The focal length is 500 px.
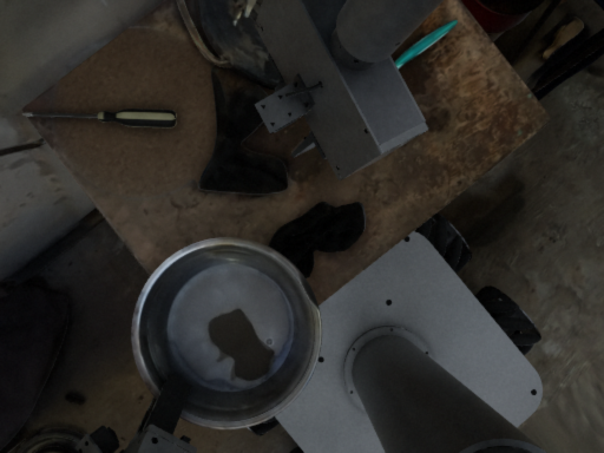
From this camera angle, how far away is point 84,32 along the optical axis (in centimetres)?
63.9

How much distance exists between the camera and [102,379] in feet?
4.304

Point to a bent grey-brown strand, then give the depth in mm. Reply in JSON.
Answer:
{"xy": [194, 33], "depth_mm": 582}

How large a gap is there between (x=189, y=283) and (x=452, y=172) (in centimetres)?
33.3

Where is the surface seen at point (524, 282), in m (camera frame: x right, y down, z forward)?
(0.607, 0.153, 1.355)

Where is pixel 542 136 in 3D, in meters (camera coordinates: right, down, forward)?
(0.662, -0.249, 1.367)

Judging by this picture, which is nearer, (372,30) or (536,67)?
(372,30)

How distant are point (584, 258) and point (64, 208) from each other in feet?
4.405

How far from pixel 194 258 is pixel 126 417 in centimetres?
99.5

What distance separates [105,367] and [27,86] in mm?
878

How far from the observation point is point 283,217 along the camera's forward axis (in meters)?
0.589

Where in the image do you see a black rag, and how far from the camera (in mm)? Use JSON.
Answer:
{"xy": [229, 164], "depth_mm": 568}

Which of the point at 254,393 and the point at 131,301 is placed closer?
the point at 254,393

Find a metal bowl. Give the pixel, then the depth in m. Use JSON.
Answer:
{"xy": [221, 316], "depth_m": 0.529}

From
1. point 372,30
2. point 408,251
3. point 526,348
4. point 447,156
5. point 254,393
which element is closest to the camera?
point 372,30

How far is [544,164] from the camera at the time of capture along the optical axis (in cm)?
136.5

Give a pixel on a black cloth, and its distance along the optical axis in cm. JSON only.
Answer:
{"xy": [333, 237], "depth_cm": 57.7}

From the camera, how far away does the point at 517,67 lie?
4.497 ft

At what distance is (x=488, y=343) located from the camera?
1.055 metres

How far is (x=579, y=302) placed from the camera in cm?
135.8

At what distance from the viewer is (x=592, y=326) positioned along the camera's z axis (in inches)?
53.44
